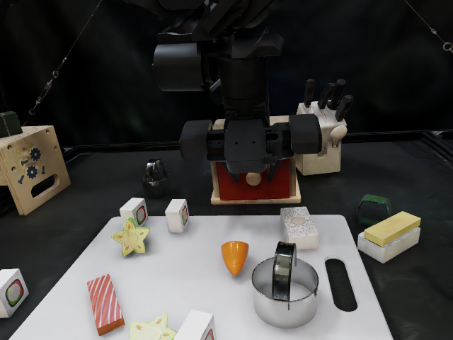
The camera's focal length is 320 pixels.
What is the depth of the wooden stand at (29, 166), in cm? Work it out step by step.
Actual size ≈ 13.2 cm
Edge pixels: (20, 134), (41, 204)
Size in the image = √((41 − 20)² + (204 − 134)²) = 73 px
Distance from the camera = focal length × actual size / size in the image = 320 × 13.2 / 73 = 57.9 cm
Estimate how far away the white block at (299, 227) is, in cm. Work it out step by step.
Actual size ≈ 4.4 cm
Edge pixels: (282, 229), (315, 227)
Size in the image = √((315 − 282)² + (229 − 227)²) = 33 px
Distance from the camera = focal length × actual size / size in the image = 320 × 4.4 / 33 = 42.7 cm
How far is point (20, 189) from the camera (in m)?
0.55
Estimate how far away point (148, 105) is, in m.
0.81
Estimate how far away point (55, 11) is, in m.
0.74
